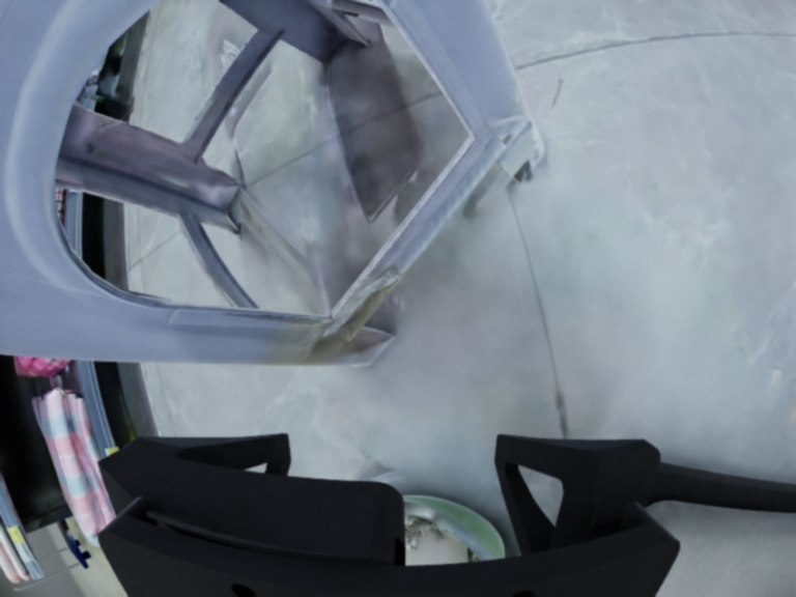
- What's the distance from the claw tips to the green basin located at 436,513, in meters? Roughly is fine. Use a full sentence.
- Measured from the fingertips, the green basin located at 436,513 is 0.28 m away.
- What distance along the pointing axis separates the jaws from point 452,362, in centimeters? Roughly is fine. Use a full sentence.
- Moving straight along its axis, the tool tip reaches the level of point 452,362 after 29 cm.
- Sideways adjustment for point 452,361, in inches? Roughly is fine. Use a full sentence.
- Lining my fingers up with point 452,361 takes a sideways move of 3 in to the right.
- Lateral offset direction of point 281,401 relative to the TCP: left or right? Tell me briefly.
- In this image, point 281,401 sits on the gripper's left.
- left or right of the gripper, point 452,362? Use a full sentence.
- In the photo, point 452,362 is found to the right of the gripper.
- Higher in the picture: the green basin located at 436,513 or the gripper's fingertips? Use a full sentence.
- The gripper's fingertips are higher in the picture.
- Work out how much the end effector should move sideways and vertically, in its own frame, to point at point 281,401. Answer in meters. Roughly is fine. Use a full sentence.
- It's 0.19 m to the left and 0.13 m down in the gripper's frame.
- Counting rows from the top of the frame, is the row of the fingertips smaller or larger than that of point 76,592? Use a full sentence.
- The row number is smaller for the fingertips.
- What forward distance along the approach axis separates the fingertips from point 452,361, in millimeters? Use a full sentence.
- Only counting the approach direction, point 452,361 is forward of the fingertip plane by 287 mm.
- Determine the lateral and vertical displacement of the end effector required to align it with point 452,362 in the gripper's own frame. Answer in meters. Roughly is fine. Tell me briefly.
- It's 0.07 m to the right and 0.03 m down.
